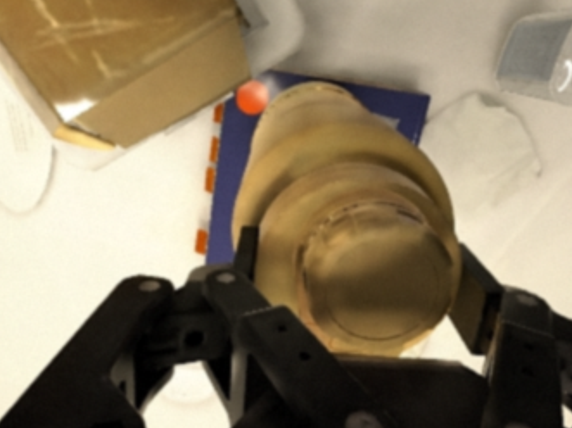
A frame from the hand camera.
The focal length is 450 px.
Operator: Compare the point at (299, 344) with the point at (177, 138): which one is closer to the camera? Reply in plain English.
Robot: the point at (299, 344)
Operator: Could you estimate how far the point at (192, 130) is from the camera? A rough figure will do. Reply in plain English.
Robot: Around 44 cm.
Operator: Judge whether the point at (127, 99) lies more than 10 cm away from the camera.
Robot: yes
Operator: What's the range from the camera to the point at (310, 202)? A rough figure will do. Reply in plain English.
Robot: 14 cm or so.
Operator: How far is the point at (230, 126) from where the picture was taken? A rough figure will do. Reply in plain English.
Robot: I'd estimate 40 cm.
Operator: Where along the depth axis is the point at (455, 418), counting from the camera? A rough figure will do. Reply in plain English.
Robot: I'd estimate 8 cm.
